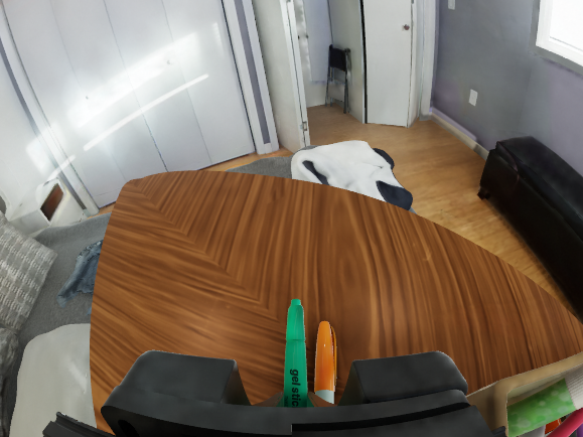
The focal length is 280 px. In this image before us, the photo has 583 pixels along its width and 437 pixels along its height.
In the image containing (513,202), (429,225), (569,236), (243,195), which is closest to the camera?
(429,225)

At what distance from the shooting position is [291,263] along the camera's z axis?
23.3 cm

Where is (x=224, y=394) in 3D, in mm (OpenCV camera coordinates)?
(-11, 28, 37)

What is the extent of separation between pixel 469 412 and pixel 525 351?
0.659 ft

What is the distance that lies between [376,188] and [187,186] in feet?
2.445

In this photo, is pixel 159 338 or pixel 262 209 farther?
pixel 262 209

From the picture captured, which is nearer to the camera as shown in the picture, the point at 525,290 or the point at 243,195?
the point at 525,290

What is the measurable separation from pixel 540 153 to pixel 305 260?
1.745 meters

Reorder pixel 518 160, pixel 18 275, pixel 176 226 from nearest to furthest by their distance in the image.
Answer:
pixel 176 226 → pixel 18 275 → pixel 518 160

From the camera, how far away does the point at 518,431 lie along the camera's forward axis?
7.3 cm

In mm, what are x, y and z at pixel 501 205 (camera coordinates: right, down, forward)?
(1274, -81, 1346)

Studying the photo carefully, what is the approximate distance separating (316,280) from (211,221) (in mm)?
131

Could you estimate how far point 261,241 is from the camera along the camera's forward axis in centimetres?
25.5

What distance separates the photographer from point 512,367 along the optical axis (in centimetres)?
13.6

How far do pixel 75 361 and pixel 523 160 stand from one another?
6.396 feet

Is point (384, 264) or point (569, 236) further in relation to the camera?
point (569, 236)

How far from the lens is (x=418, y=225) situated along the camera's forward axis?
0.808ft

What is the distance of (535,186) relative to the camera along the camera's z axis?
41.16 inches

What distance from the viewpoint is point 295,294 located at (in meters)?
0.211

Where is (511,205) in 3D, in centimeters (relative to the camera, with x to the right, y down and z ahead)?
(127.9, -7.9, 126.6)

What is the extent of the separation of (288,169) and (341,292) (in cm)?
99.2

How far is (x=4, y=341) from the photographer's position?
50.4cm

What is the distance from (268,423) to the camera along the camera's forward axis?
30mm
